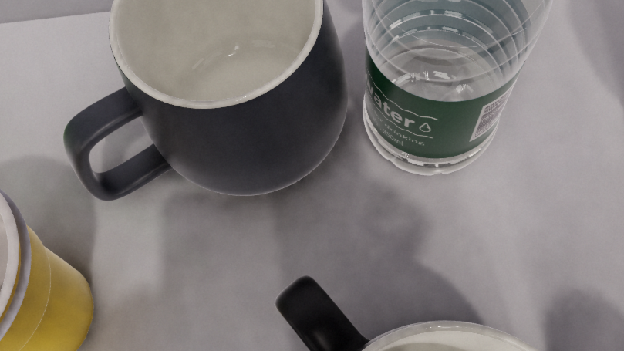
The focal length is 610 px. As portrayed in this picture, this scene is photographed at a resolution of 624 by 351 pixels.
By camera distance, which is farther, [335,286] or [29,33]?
[29,33]

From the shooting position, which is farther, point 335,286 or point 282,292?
point 335,286

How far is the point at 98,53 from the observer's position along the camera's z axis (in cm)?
32.5

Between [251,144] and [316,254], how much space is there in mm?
71

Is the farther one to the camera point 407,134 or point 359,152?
point 359,152

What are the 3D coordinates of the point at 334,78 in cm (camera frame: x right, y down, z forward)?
(0.9, -3.8, 24.0)

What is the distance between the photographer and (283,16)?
288 mm

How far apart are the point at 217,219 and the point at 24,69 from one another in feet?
0.460

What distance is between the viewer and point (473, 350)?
23.0 cm

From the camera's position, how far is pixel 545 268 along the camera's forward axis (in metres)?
0.265

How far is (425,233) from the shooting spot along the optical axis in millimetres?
275

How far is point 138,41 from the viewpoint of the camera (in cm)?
25.3

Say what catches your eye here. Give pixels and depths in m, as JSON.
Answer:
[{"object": "dark grey mug", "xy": [261, 117], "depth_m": 0.216}, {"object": "clear water bottle", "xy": [419, 56], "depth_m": 0.189}]

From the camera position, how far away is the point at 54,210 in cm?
29.4

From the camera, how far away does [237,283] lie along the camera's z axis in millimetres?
274

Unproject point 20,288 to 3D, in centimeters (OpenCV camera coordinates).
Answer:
(-9.3, 3.6, 19.5)

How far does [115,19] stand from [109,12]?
0.123 m

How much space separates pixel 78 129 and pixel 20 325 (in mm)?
71
